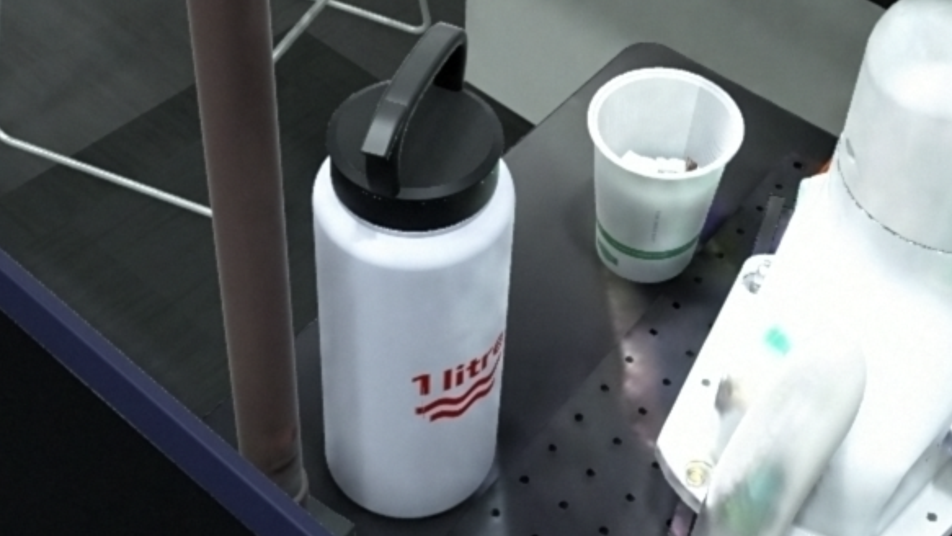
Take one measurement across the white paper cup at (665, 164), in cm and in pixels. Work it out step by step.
Physical size ~ 12.9 cm
Edge pixels: (665, 69), (665, 279)
Size in pixels = 279 - 69 = 210 px
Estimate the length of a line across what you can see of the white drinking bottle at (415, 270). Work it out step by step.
Physical size ~ 8.7 cm
Edge pixels: (317, 270), (509, 270)
Size in pixels = 509 - 317 = 192 px
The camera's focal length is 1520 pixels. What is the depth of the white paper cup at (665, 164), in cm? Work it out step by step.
Distance = focal length * physical size / size in pixels = 1520 * 12.9 / 210 = 93.4 cm
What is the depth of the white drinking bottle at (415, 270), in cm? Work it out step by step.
Distance = focal length * physical size / size in pixels = 1520 * 8.7 / 192 = 68.9 cm
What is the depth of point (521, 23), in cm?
222.1
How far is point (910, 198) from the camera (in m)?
0.697
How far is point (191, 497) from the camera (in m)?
0.403
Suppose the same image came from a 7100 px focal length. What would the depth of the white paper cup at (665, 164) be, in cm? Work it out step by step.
Distance = focal length * physical size / size in pixels = 7100 * 12.9 / 210 = 436.1 cm
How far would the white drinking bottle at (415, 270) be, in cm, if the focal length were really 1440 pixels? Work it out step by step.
Distance = focal length * physical size / size in pixels = 1440 * 8.7 / 192 = 65.2 cm
